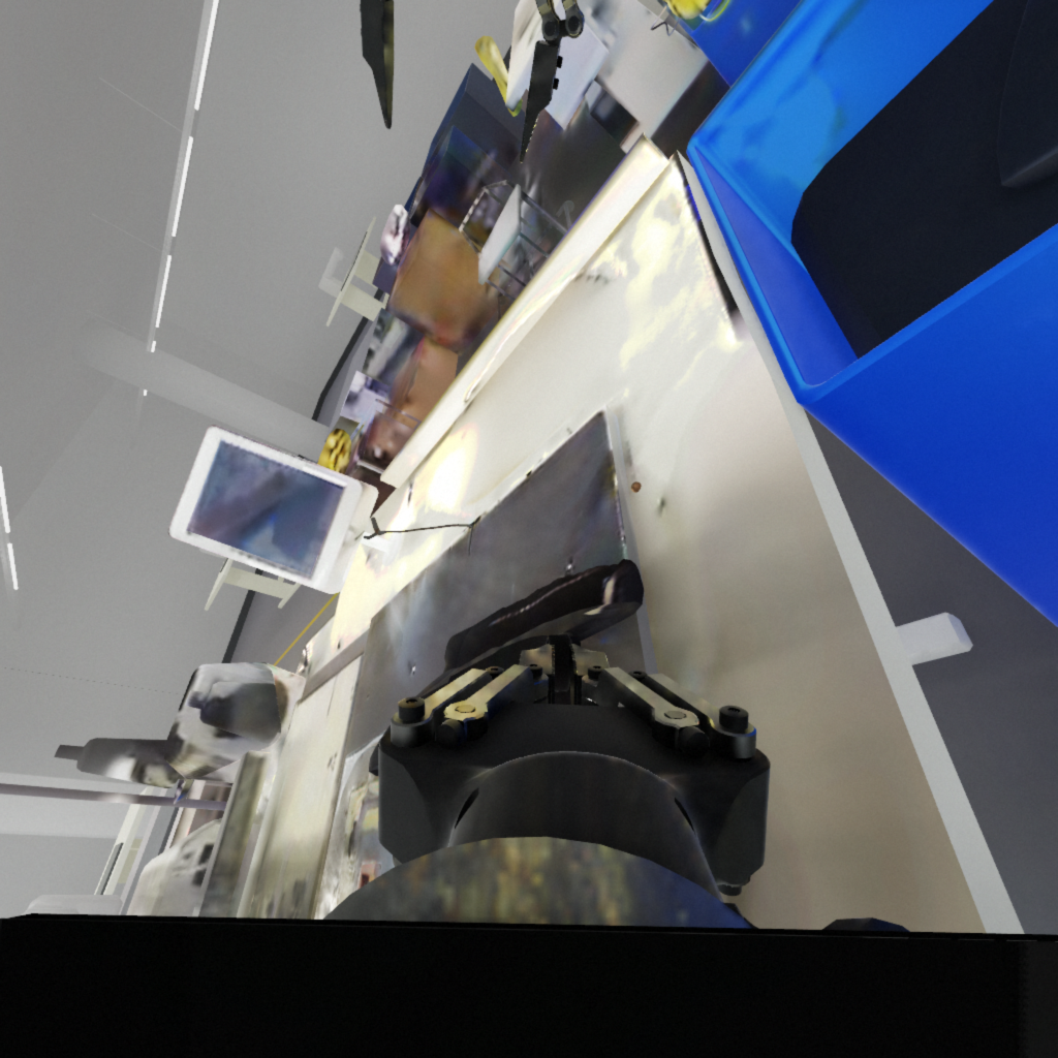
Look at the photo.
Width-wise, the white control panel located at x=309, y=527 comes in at 152 mm.
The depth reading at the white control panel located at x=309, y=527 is 653 mm.
